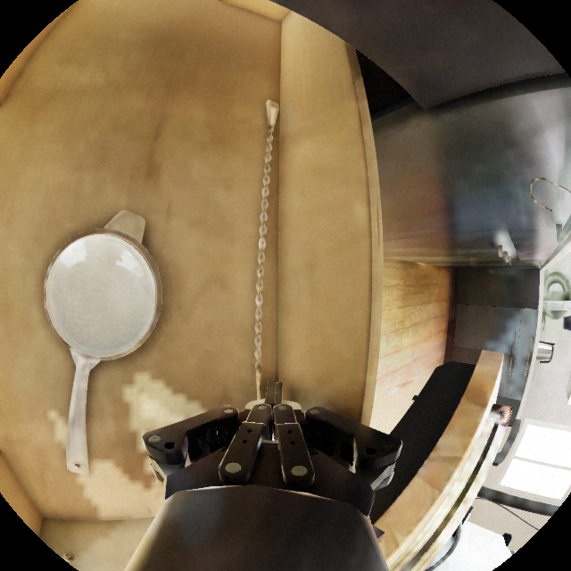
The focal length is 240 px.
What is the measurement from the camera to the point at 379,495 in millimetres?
194

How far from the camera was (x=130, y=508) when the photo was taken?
109 millimetres

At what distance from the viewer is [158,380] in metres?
0.13

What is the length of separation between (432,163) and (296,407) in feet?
0.72

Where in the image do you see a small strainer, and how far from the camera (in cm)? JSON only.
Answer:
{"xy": [92, 305], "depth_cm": 9.0}

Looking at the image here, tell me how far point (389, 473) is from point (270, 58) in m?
0.34

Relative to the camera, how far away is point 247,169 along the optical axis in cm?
16.5

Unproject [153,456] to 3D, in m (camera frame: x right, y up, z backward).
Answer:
(-0.062, -0.080, -0.082)

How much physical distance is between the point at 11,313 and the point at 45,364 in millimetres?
39

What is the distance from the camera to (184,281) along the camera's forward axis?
0.14 metres

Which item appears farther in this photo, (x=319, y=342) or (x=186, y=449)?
(x=319, y=342)

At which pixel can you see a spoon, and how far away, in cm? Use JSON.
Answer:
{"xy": [274, 106], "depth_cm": 17.0}

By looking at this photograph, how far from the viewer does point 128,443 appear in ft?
0.39

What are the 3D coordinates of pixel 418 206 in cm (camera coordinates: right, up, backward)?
(18.4, 10.9, -28.9)

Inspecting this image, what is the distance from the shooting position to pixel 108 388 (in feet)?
0.38

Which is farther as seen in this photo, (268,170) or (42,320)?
(268,170)

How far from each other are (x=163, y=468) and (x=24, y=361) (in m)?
0.11

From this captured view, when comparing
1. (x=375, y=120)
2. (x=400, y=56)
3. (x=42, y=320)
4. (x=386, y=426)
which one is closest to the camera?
(x=400, y=56)

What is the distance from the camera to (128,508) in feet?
0.35
